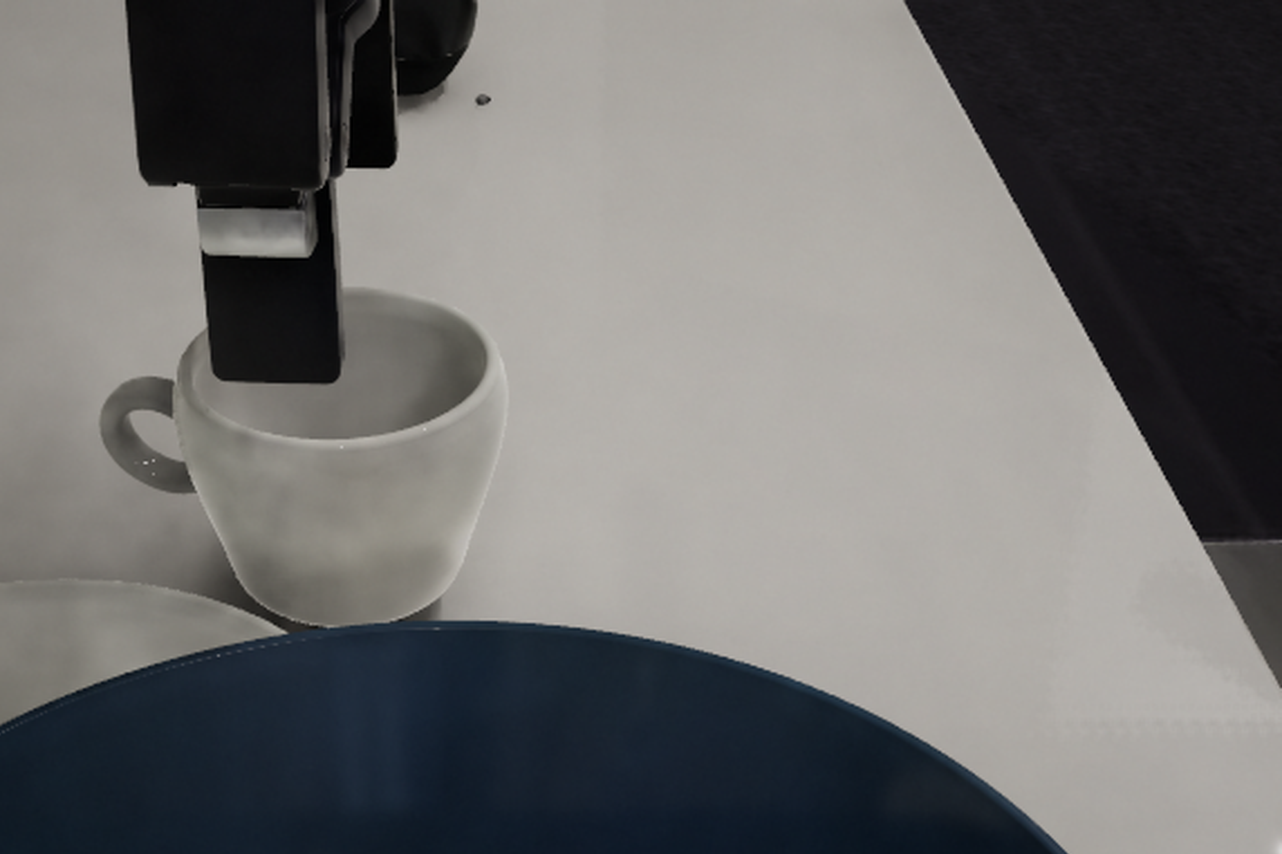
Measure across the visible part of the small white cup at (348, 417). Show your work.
Real size ≈ 6.7 cm
Opposite edges: (224, 547), (456, 307)
Size in pixels = √((456 − 224)² + (547 − 307)²) = 334 px
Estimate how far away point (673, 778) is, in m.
0.333
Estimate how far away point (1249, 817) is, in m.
0.405
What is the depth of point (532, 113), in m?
0.680
